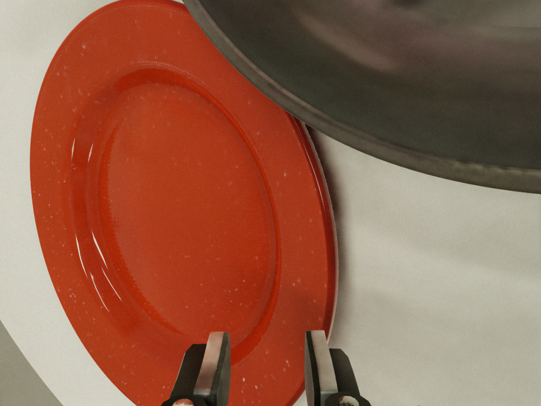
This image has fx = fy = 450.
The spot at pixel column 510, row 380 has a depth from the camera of 182 mm.
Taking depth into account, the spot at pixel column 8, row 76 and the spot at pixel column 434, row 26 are 352 mm apart.
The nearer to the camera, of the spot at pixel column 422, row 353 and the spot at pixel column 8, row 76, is the spot at pixel column 422, row 353.
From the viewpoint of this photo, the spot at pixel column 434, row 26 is 168 mm away.
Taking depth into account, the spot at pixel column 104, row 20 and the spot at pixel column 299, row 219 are 161 mm apart.
